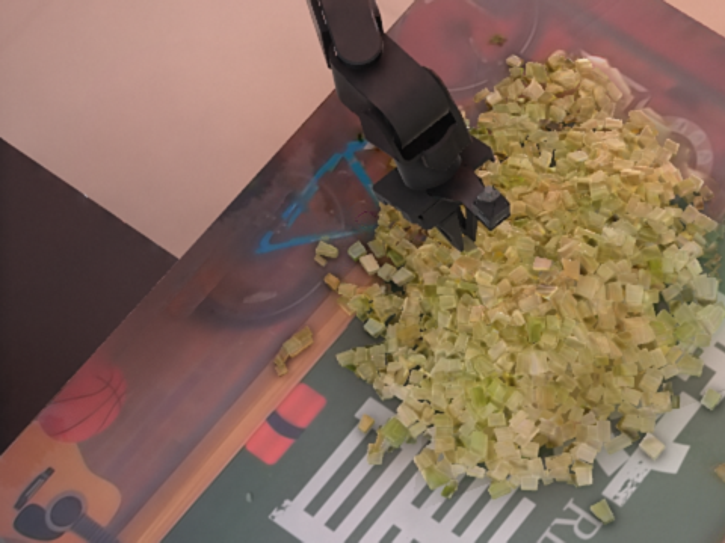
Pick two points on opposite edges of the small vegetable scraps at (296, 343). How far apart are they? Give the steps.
True size ≈ 5.1 cm
Opposite edges: (276, 369), (309, 329)
Apparent size = sqrt((309 - 276)^2 + (369 - 329)^2) = 52 px
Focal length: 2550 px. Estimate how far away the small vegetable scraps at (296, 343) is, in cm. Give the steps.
Distance from the camera = focal length * true size / apparent size = 2550 * 5.1 / 52 = 250.1 cm
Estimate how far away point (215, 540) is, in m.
2.370
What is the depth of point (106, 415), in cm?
243.6
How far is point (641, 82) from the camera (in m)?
2.578
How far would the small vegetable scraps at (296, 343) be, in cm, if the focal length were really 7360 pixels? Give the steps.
Distance from the camera = focal length * true size / apparent size = 7360 * 5.1 / 52 = 721.8 cm
